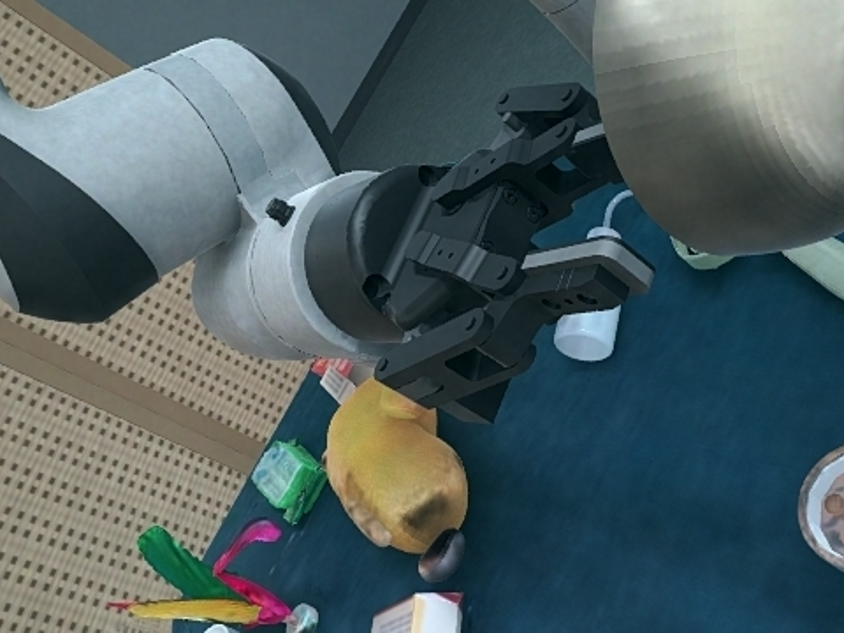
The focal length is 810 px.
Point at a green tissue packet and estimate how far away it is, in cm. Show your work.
Location: (283, 489)
Edge pixels: (269, 499), (311, 457)
Apparent size = √((311 - 269)² + (499 - 457)²) = 59 px
Actual size ≈ 7.0 cm
Depth = focal length · actual size / apparent size = 810 · 7.0 / 59 = 96.1 cm
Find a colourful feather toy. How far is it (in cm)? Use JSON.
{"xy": [229, 595], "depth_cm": 78.2}
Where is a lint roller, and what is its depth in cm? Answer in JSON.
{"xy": [834, 266], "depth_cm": 50.9}
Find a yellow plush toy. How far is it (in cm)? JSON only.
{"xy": [422, 498], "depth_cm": 63.9}
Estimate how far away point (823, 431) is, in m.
0.485
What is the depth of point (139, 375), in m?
1.375
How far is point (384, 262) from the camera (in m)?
0.326
